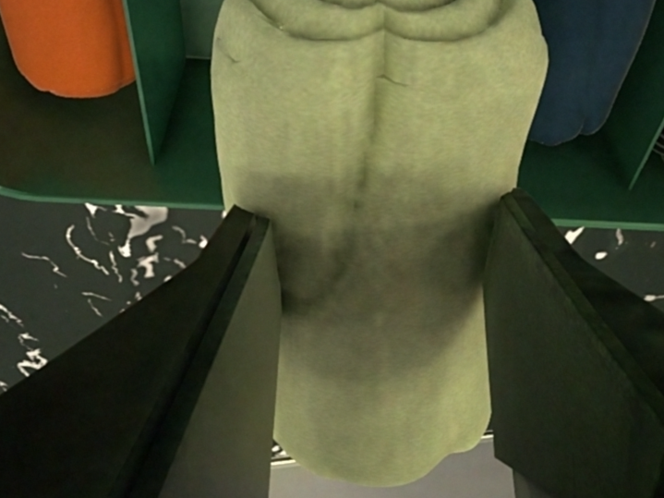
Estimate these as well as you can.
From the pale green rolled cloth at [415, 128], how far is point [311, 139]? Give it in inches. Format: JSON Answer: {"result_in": 0.5}
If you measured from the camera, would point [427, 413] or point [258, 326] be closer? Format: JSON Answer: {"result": "point [258, 326]"}
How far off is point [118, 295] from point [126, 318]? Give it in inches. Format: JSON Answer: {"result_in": 13.3}
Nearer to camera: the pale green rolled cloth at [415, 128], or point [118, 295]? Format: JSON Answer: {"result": "pale green rolled cloth at [415, 128]"}
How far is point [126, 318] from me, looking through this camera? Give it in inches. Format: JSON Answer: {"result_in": 2.7}
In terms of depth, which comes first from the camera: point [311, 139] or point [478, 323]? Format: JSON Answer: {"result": "point [311, 139]"}
